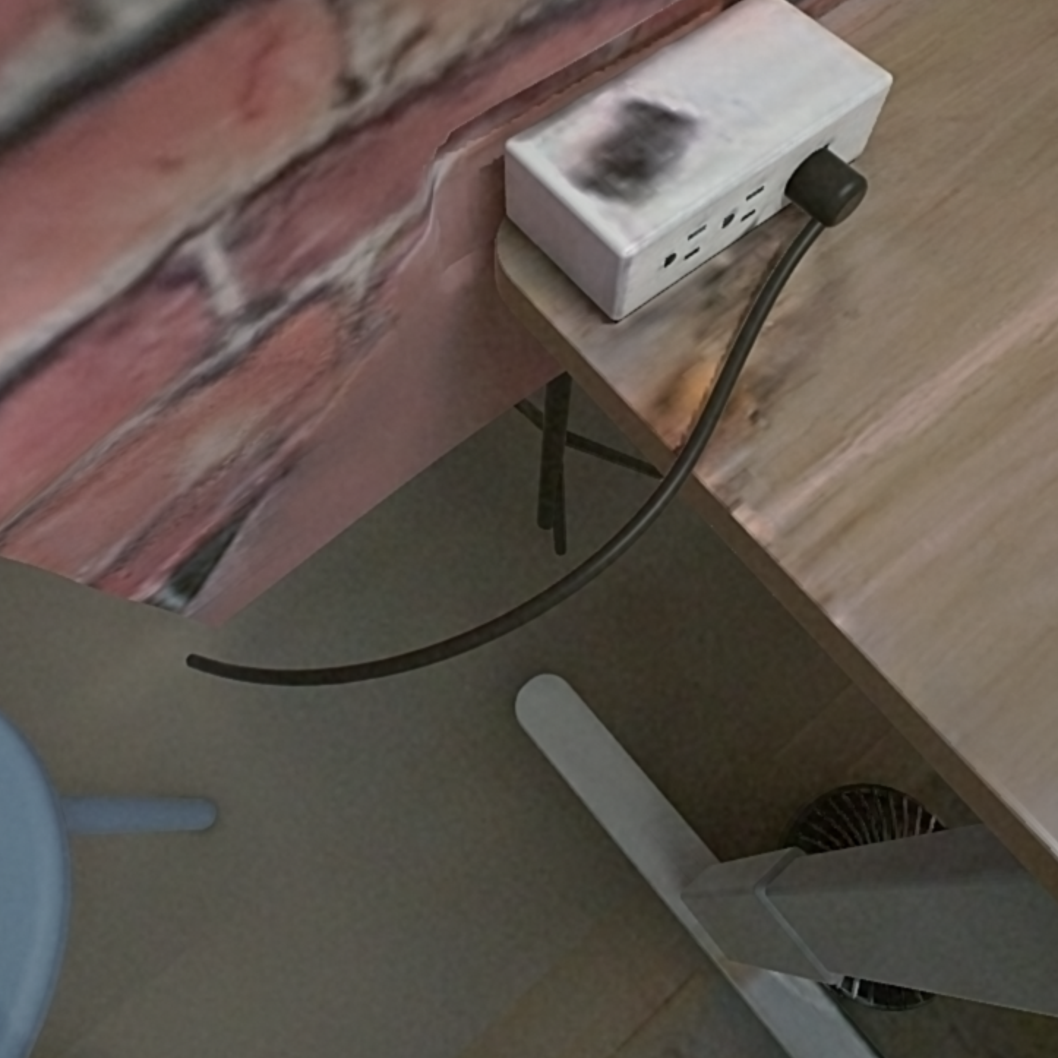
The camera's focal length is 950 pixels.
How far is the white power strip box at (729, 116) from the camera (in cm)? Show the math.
Real size ≈ 14.7 cm
Endpoints: (539, 247), (842, 39)
Size in pixels = sqrt((842 - 539)^2 + (247 - 39)^2) = 368 px
Depth = focal length * real size / size in pixels = 950 * 14.7 / 368 = 37.9 cm
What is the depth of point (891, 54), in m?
0.44
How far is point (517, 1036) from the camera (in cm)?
98.8
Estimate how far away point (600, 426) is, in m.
1.32
